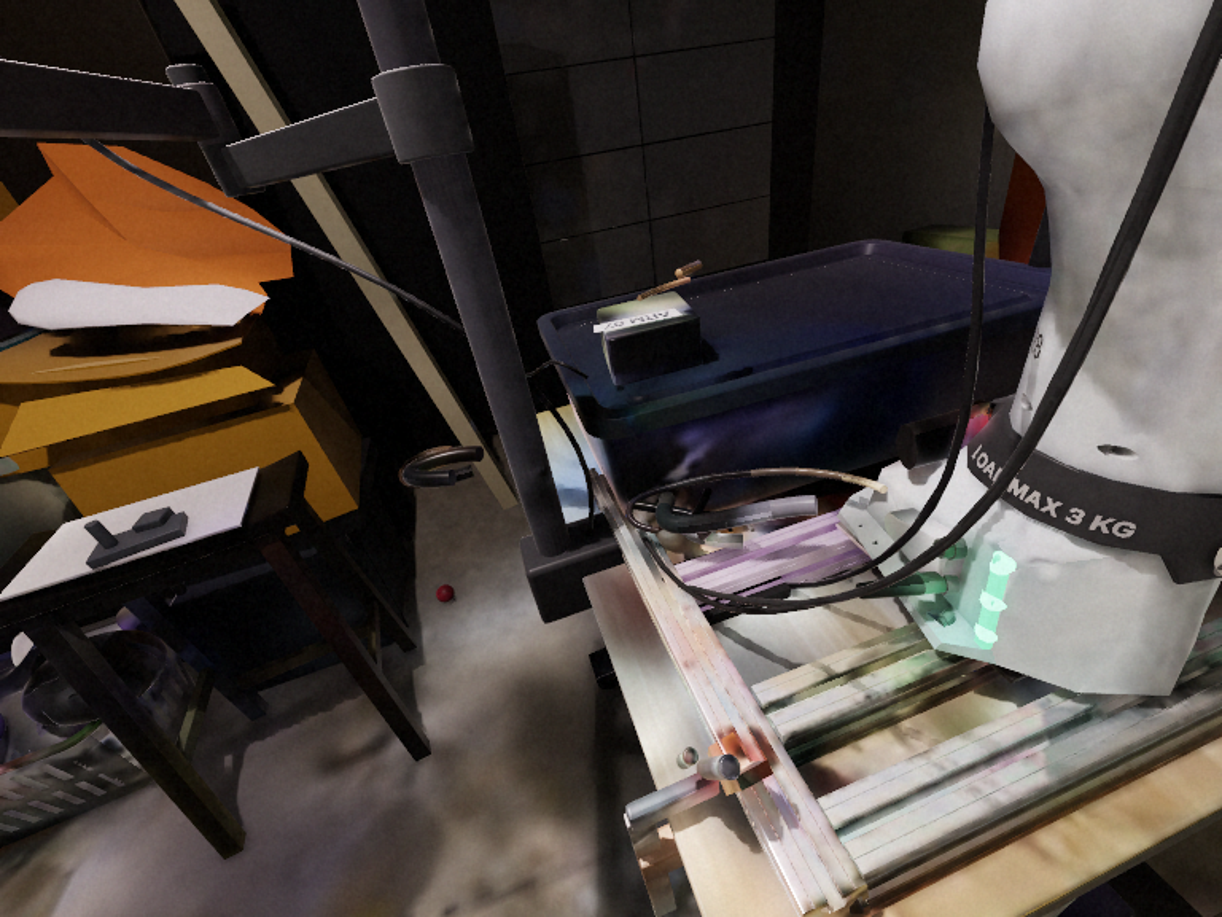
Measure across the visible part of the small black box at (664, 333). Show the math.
Actual size ≈ 10.8 cm
Endpoints: (603, 349), (699, 324)
Apparent size = √((699 - 603)² + (349 - 324)²) = 99 px
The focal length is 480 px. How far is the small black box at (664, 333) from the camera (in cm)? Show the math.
Depth = focal length × actual size / apparent size = 480 × 10.8 / 99 = 52.4 cm
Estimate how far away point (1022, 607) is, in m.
0.288
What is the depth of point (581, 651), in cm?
128.4
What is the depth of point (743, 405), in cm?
45.2
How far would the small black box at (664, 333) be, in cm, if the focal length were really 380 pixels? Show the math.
Depth = focal length × actual size / apparent size = 380 × 10.8 / 99 = 41.5 cm
